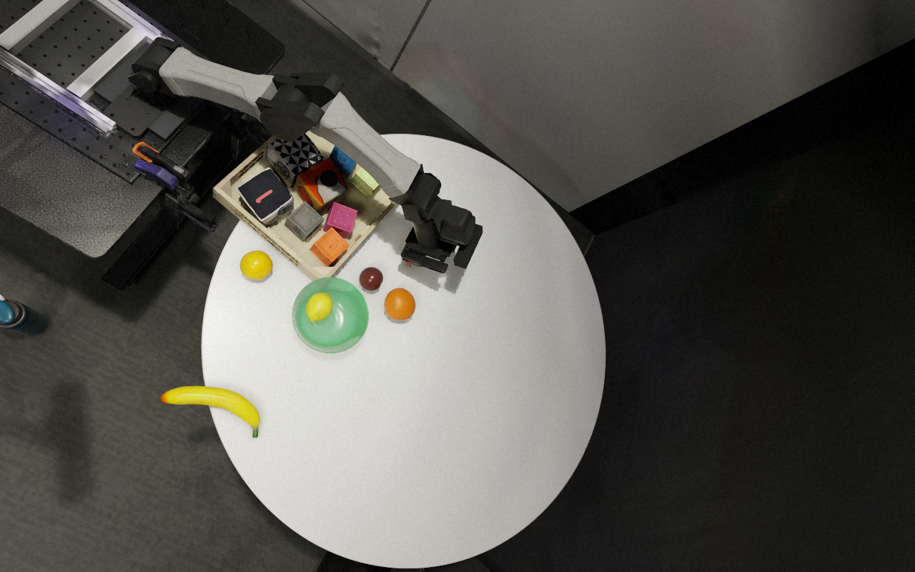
For the large cube @ <266, 200>, the width is eight centimetres.
A string stretched from the large cube @ <266, 200> to the drinking bottle @ <22, 314> would measure eighty-two centimetres.
Comparing how far the orange-red picture block @ <309, 184> and the drinking bottle @ <22, 314> are from the camera, the nearer is the orange-red picture block.
The distance separating the yellow toy banana @ <246, 407> and the grey block @ <310, 217> is roughly forty centimetres.
